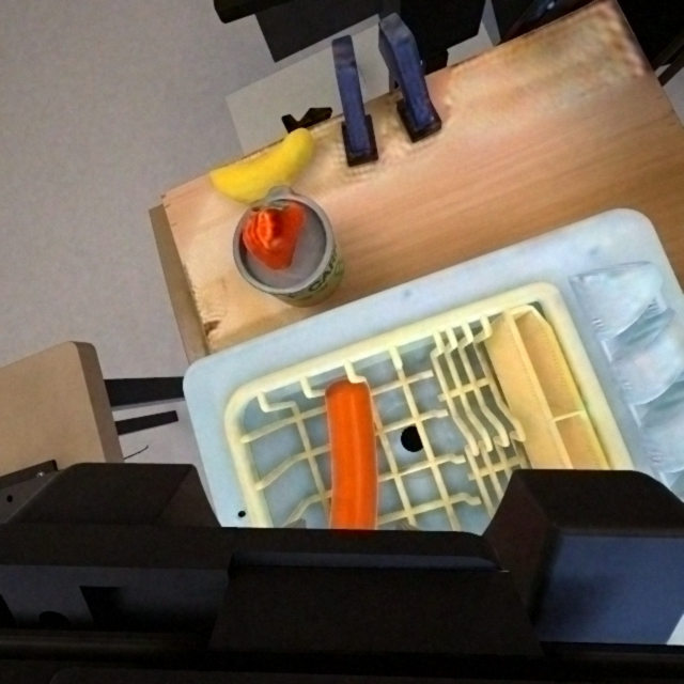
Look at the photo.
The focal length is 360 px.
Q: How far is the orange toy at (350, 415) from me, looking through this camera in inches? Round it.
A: 8 inches
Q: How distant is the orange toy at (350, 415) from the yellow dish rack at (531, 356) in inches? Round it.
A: 4 inches
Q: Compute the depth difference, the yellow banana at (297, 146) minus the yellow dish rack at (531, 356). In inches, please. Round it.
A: 3 inches
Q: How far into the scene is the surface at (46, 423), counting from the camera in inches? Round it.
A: 13 inches
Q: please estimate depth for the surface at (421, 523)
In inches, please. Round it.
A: 9 inches
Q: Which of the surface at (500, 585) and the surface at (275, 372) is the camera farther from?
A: the surface at (275, 372)
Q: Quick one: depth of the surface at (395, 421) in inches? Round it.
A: 9 inches
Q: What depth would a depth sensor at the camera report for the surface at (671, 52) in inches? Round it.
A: 33 inches
